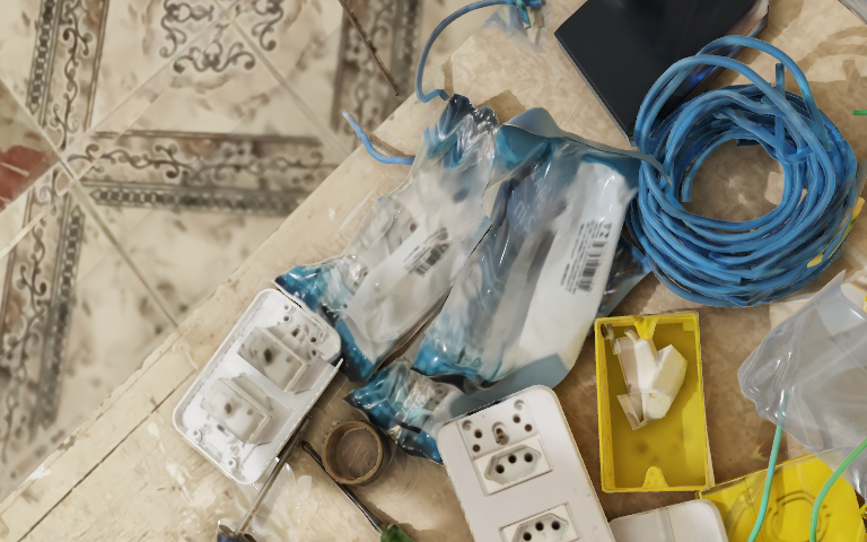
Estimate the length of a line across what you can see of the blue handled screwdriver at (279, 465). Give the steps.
Physical span ~ 7.5 cm
Opposite edges: (252, 511), (310, 416)
Apparent span = sqrt((310 - 252)**2 + (511 - 416)**2) = 111 px
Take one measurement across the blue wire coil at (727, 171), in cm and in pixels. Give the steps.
Physical span ~ 15.6 cm
Opposite edges: (659, 76), (808, 284)
Apparent span = sqrt((808 - 659)**2 + (284 - 76)**2) = 256 px
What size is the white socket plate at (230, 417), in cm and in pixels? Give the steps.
Physical span ~ 12.1 cm
Opposite edges: (206, 458), (310, 316)
Apparent span = sqrt((310 - 206)**2 + (458 - 316)**2) = 176 px
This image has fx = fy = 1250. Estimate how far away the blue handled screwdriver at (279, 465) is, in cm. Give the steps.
Distance = focal length * physical span / apparent span = 1250 * 7.5 / 111 = 84.5 cm
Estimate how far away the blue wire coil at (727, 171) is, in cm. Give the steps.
Distance = focal length * physical span / apparent span = 1250 * 15.6 / 256 = 76.2 cm
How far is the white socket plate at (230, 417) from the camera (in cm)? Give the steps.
Distance = focal length * physical span / apparent span = 1250 * 12.1 / 176 = 85.9 cm
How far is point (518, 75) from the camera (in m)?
0.866
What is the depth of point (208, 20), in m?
1.778
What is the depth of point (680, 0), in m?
0.817
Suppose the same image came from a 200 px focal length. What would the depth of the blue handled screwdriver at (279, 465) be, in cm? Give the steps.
Distance = focal length * physical span / apparent span = 200 * 7.5 / 111 = 13.5 cm
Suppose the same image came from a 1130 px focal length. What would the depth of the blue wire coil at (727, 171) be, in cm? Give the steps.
Distance = focal length * physical span / apparent span = 1130 * 15.6 / 256 = 68.9 cm
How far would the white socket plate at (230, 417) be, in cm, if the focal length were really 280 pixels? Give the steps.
Distance = focal length * physical span / apparent span = 280 * 12.1 / 176 = 19.2 cm
